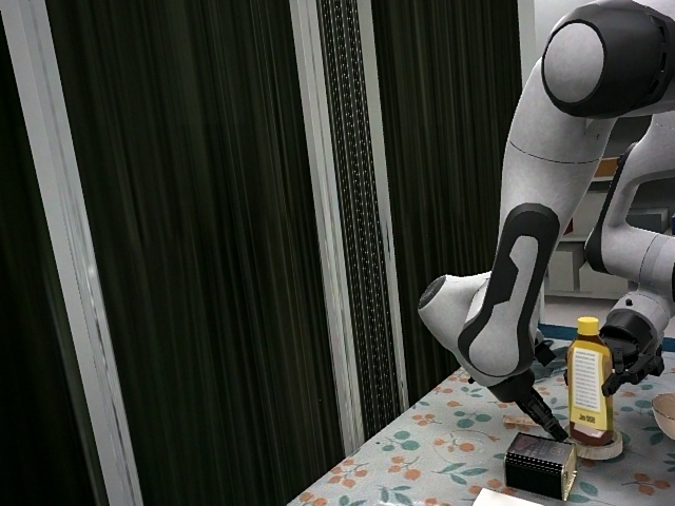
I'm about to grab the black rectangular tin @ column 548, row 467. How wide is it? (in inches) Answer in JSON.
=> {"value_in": 3.5}
